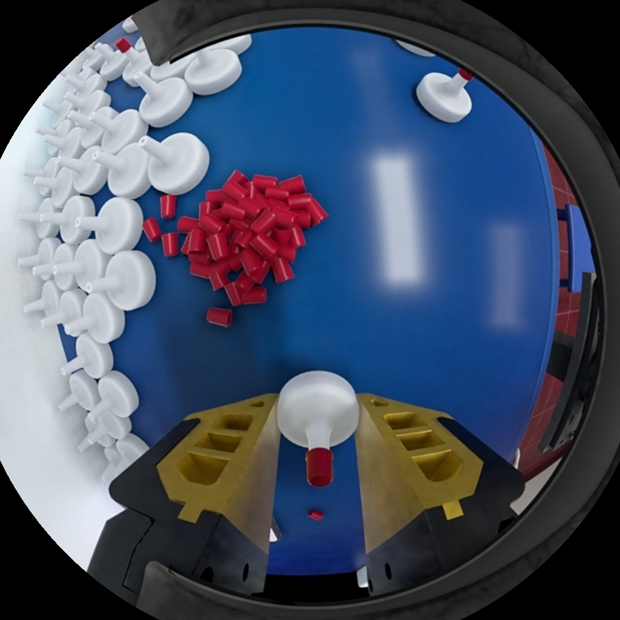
Query: Looking at this photo, what's the depth of the red plug at x=313, y=456?
A: 2.6 cm
B: 9.1 cm
C: 4.0 cm
D: 6.0 cm
Result: D: 6.0 cm
Query: In this photo, does the white nozzle at x=329, y=421 lie less than 4 cm from the point the shot was taken from?
A: No
B: Yes
Result: A: No
Query: Quick one: depth of the spot at pixel x=168, y=387?
A: 26.3 cm
B: 12.3 cm
Result: B: 12.3 cm
Query: How far is the spot at pixel x=523, y=149 from where the picture was taken?
A: 35.7 cm
B: 71.4 cm
C: 17.8 cm
D: 8.9 cm
Result: D: 8.9 cm
Query: Tell me which of the spot at pixel x=303, y=414 and the spot at pixel x=547, y=277 sits nearer to the lens.
A: the spot at pixel x=303, y=414
B: the spot at pixel x=547, y=277
Result: A: the spot at pixel x=303, y=414
Query: Guess how far the spot at pixel x=177, y=418 is from the lens.
A: 9.0 cm
B: 12.8 cm
C: 6.4 cm
D: 4.5 cm
Result: B: 12.8 cm
Query: So how far away from us is the spot at pixel x=292, y=257 in this picture?
A: 5.4 cm
B: 10.0 cm
Result: B: 10.0 cm
Query: If you stretched a string from the red plug at x=313, y=456 straight to the white nozzle at x=329, y=421, how long would it be?
Result: 1.9 cm
